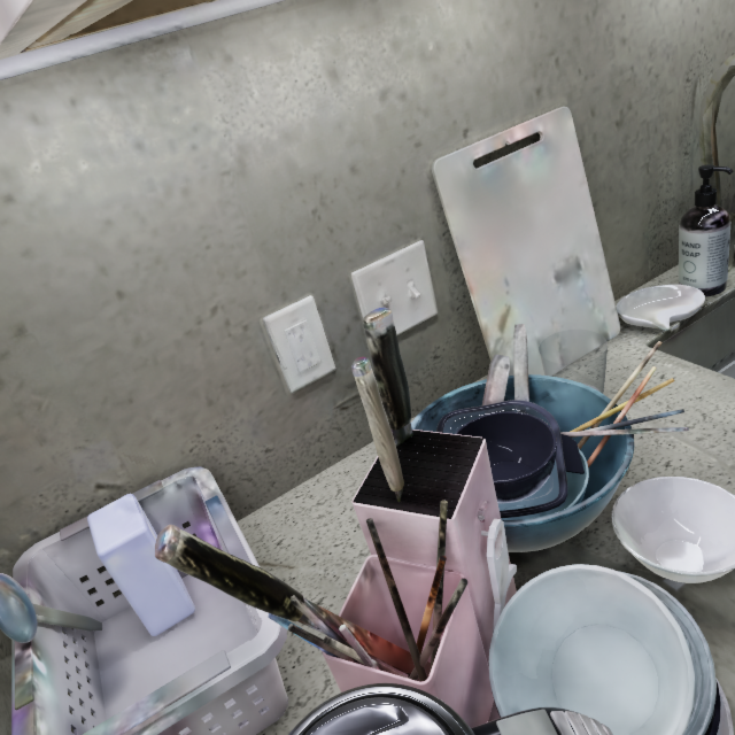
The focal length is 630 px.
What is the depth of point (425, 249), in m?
0.876
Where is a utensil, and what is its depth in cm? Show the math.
Pixel: (523, 353)
Endpoints: (519, 324), (522, 399)
Size in the image = √((522 − 519)² + (399 − 324)²) = 75 px
True size ≈ 9.9 cm
Distance = focal length × true size / size in the image = 630 × 9.9 / 75 = 83.2 cm
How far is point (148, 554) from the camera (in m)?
0.684
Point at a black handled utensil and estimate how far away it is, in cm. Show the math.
Pixel: (216, 564)
Endpoints: (278, 616), (292, 588)
Size in the image = √((292 − 278)² + (616 − 588)²) = 31 px
True size ≈ 2.2 cm
Distance = focal length × true size / size in the image = 630 × 2.2 / 31 = 44.7 cm
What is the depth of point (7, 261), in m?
0.620
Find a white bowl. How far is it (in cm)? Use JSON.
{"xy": [679, 550], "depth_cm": 65.6}
